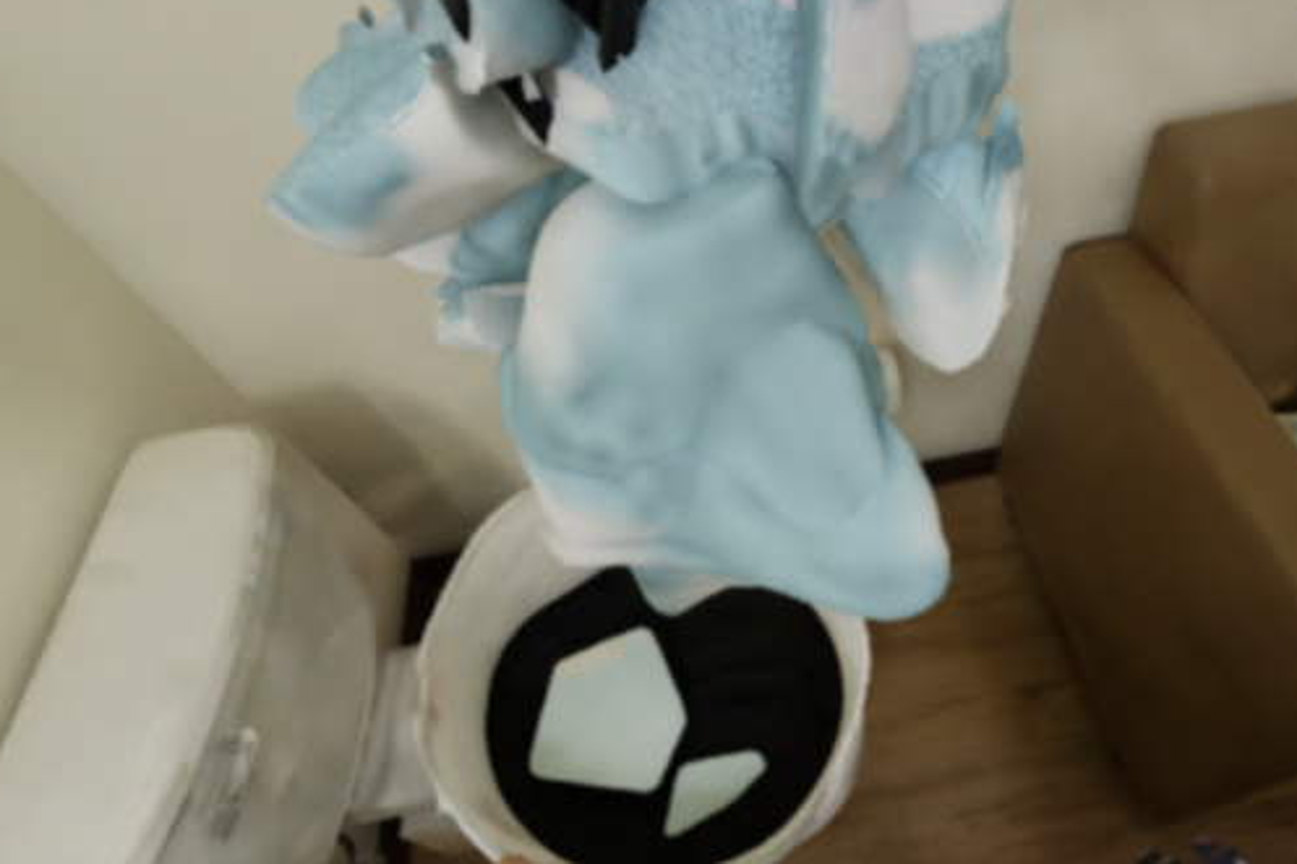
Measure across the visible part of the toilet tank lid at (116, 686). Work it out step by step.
Physical size ≈ 18.3 cm
Opposite edges: (42, 654), (211, 727)
Size in the image = sqrt((211 - 42)^2 + (727 - 654)^2) = 184 px
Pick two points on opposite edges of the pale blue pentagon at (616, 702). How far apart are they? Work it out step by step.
Physical size ≈ 16.0 cm
Opposite edges: (596, 785), (635, 629)
Size in the image = sqrt((635 - 596)^2 + (785 - 629)^2) = 161 px
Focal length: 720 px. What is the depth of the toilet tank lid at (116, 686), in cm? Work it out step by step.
Distance from the camera = focal length * physical size / size in the image = 720 * 18.3 / 184 = 71.6 cm
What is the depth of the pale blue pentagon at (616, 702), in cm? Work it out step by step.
Distance from the camera = focal length * physical size / size in the image = 720 * 16.0 / 161 = 71.6 cm
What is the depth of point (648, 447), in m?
0.342
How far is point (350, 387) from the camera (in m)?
1.115
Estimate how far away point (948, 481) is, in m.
1.655
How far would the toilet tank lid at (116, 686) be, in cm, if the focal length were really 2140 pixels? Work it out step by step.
Distance from the camera = focal length * physical size / size in the image = 2140 * 18.3 / 184 = 212.8 cm
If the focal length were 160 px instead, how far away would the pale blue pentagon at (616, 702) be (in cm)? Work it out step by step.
Distance from the camera = focal length * physical size / size in the image = 160 * 16.0 / 161 = 15.9 cm
